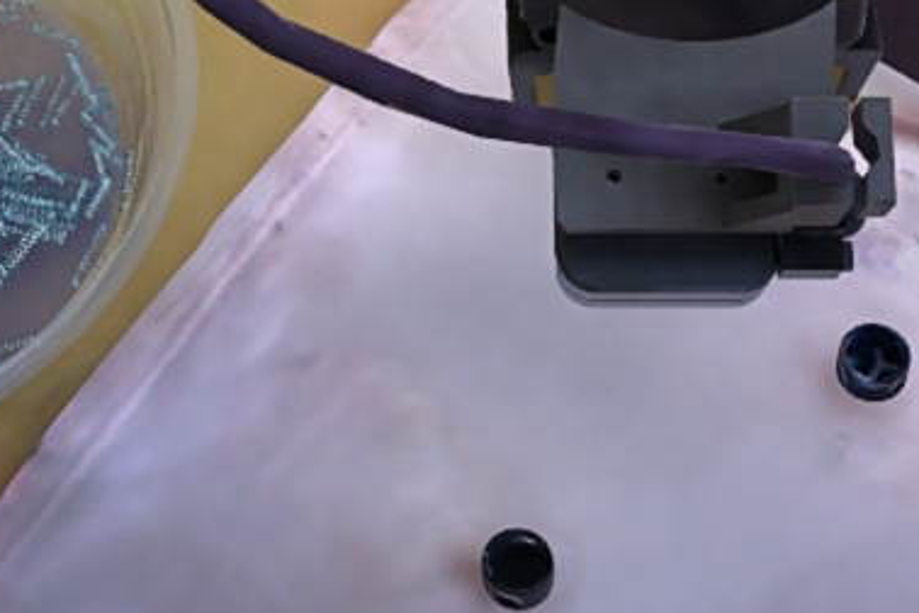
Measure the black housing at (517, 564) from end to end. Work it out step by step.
True size ≈ 1.8 cm
Edge pixels: (517, 527), (517, 609)
Size in pixels = 609 − 527 = 82 px
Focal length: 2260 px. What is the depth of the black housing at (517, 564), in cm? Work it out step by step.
Depth = focal length × true size ÷ size in pixels = 2260 × 1.8 ÷ 82 = 49.6 cm
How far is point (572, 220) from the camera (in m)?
0.427
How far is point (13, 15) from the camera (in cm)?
63.9
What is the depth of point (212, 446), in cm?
55.2
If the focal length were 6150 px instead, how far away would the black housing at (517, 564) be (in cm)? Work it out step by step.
Depth = focal length × true size ÷ size in pixels = 6150 × 1.8 ÷ 82 = 135.0 cm
